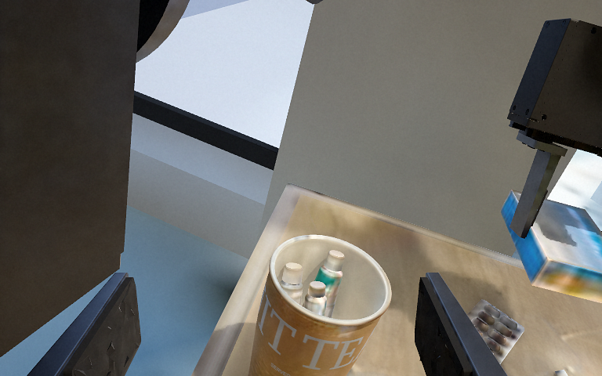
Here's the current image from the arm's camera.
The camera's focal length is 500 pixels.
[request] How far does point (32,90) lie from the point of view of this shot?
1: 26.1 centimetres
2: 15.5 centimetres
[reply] 2
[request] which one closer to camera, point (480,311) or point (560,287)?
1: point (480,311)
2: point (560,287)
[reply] 2
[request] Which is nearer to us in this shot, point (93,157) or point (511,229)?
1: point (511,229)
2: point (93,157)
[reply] 2
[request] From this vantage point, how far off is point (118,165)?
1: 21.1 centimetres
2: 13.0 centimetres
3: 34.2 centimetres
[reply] 1
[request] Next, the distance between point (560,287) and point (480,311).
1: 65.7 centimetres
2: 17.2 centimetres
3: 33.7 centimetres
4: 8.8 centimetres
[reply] 2
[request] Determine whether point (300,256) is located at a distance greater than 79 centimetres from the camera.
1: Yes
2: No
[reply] 2
